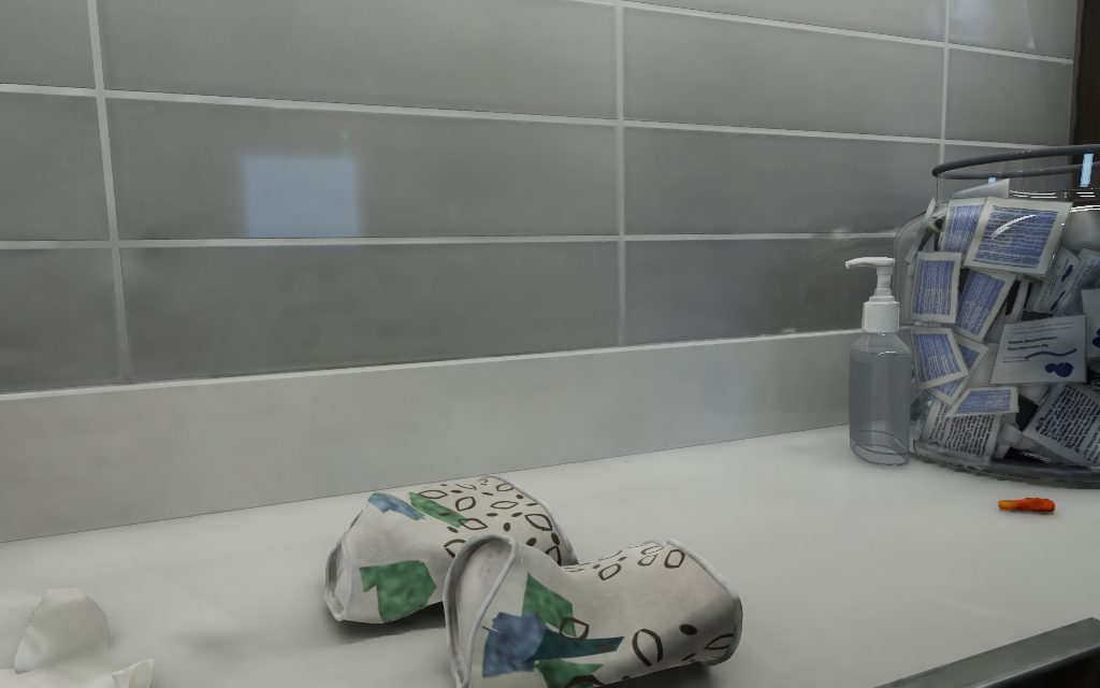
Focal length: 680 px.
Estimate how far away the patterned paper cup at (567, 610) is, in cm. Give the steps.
Real size ≈ 12.8 cm
Opposite edges: (444, 610), (742, 610)
Apparent size = 742 − 444 = 298 px
Depth = focal length × real size / apparent size = 680 × 12.8 / 298 = 29.2 cm
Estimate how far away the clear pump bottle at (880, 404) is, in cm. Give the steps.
Real size ≈ 11.1 cm
Opposite edges: (880, 333), (880, 465)
Apparent size = 465 − 333 = 132 px
Depth = focal length × real size / apparent size = 680 × 11.1 / 132 = 57.2 cm
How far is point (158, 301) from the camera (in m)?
0.49
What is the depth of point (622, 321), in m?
0.63
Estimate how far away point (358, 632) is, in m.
0.33
